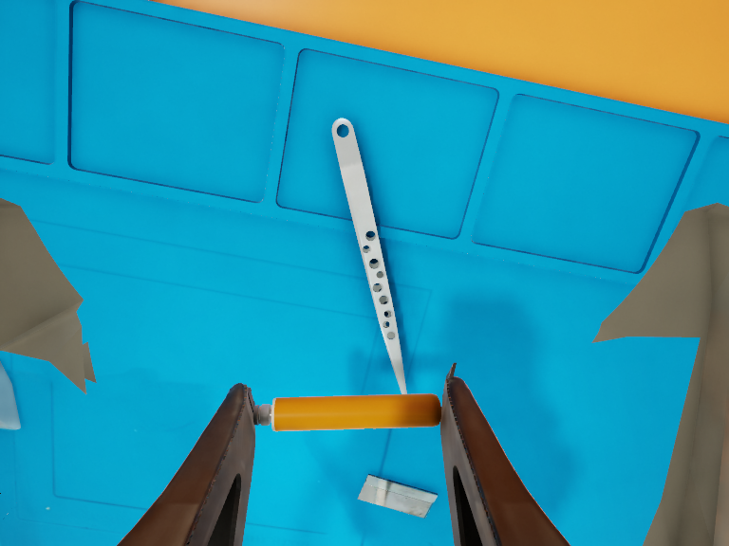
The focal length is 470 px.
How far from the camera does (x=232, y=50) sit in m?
0.178

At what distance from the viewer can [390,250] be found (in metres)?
0.204

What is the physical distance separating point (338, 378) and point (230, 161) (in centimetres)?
11.0

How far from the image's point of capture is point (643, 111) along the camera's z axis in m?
0.185

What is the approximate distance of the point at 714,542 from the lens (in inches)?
0.72

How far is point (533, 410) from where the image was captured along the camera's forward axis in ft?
0.759

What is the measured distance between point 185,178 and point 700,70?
210 mm

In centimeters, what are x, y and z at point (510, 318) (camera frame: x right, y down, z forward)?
(6.7, 2.1, 21.5)

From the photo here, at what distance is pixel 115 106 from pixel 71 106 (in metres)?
0.017

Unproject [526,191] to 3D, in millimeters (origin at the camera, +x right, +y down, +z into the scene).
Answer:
(68, -34, 196)

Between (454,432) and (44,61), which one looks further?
(44,61)

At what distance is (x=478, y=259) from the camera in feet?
0.675

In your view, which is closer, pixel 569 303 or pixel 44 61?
pixel 44 61

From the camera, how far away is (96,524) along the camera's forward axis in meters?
0.251

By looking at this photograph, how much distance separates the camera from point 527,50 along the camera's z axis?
0.594ft

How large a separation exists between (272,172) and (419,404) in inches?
4.58

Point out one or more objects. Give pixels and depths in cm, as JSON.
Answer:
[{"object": "orange cylinder", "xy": [428, 405], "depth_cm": 11.6}, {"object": "silver metal plate", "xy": [382, 486], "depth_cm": 24.3}, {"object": "silver perforated tweezers", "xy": [349, 144], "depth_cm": 18.5}]

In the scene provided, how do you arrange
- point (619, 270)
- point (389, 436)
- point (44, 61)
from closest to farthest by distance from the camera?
point (44, 61), point (619, 270), point (389, 436)
